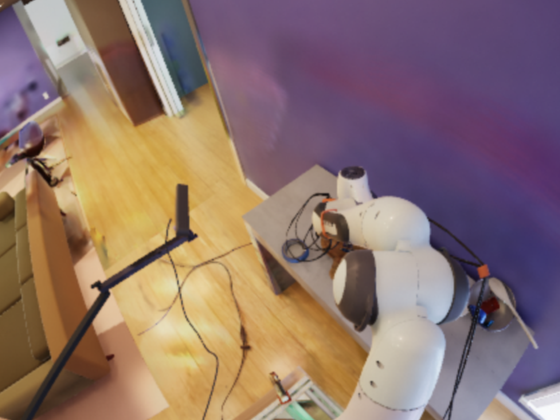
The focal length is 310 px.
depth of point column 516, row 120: 58.1 cm.
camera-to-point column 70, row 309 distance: 158.1 cm.
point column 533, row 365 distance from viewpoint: 91.6 cm.
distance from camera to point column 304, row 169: 161.8 cm.
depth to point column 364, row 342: 95.0 cm.
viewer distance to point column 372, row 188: 124.2 cm.
